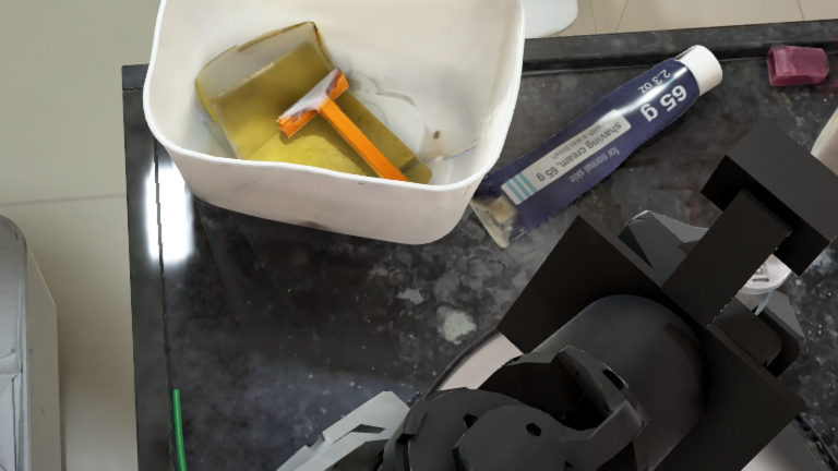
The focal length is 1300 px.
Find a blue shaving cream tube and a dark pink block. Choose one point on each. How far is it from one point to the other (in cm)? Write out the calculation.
Blue shaving cream tube: pixel (642, 116), depth: about 74.9 cm
Dark pink block: pixel (811, 61), depth: about 77.3 cm
Offset in the image plane: about 11.0 cm
Depth offset = 77.3 - 74.9 = 2.4 cm
Total distance = sqrt(offset in the image plane^2 + depth offset^2) = sqrt(11.0^2 + 2.4^2) = 11.3 cm
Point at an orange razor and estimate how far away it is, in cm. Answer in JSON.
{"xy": [356, 134], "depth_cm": 71.2}
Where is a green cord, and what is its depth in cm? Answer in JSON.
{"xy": [178, 442], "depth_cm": 65.4}
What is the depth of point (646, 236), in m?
0.478
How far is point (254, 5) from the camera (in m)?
0.707
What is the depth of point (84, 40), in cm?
179.5
